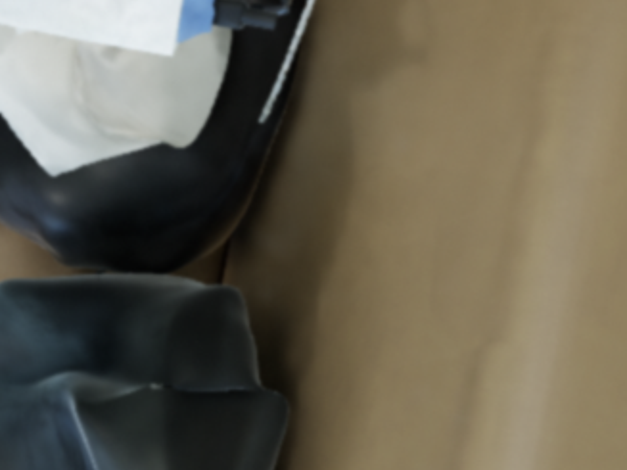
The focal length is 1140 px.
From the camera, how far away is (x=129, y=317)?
2.090 ft

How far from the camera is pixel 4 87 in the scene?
27.34 inches

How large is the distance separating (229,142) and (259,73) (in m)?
0.05

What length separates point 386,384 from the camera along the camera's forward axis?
1.842ft

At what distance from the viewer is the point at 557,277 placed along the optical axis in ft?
1.64

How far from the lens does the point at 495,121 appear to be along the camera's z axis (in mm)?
534

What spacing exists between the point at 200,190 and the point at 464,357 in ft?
0.95

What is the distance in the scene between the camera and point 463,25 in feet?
1.86

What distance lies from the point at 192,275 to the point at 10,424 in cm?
29.7

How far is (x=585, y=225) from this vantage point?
0.50m

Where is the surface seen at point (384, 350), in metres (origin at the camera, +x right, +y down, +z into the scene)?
(0.035, 0.056, 0.569)

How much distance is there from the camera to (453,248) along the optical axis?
0.54m

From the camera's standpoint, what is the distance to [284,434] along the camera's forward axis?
0.63 m

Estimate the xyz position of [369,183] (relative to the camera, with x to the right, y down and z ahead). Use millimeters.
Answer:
(30, -28, 611)

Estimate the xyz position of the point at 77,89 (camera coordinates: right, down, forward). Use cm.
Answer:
(-14.6, -9.0, 69.3)

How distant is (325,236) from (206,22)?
0.743 feet
